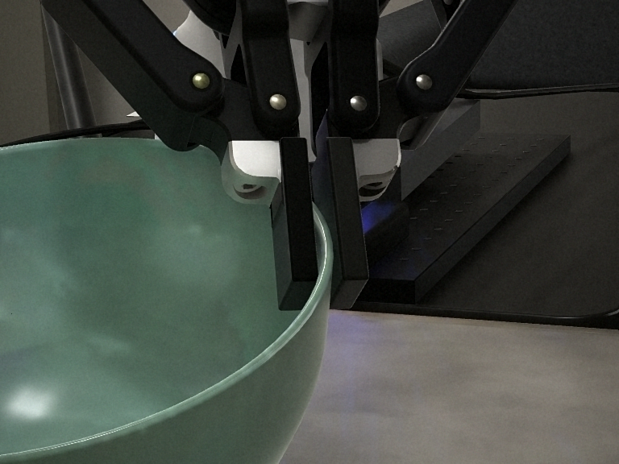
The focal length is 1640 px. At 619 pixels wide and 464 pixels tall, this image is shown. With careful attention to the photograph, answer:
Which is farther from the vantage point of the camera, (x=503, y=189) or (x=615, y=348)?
(x=503, y=189)

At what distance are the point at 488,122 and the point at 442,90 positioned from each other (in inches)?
45.04

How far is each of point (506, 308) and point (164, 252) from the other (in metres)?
0.546

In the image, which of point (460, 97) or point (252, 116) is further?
point (460, 97)

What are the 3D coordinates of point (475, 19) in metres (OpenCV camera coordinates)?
(0.042, -0.054, 0.417)

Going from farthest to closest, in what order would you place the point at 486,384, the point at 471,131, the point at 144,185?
the point at 471,131 → the point at 486,384 → the point at 144,185

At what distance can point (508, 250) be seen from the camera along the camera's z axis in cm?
110.3

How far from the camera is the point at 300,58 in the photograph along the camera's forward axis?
1.126m

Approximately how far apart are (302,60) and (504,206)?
18.7cm

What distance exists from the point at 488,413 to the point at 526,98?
893 millimetres

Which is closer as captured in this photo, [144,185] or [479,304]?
[144,185]

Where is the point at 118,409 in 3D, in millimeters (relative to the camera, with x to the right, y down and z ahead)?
(-53, 49, 452)

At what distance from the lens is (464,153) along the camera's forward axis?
133.9cm

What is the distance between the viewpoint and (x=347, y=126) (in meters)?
0.401

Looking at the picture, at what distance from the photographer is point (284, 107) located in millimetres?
397

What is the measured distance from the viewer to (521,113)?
1.582 meters

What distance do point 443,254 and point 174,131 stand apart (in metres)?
0.653

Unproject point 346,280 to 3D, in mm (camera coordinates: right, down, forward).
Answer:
(9, 12, 387)

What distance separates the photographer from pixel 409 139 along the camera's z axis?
42.6cm

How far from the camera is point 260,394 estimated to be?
35.5 centimetres

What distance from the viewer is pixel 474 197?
1189 mm

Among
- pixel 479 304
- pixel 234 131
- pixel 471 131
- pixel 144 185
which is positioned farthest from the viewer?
pixel 471 131

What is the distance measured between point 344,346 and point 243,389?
55.7 centimetres
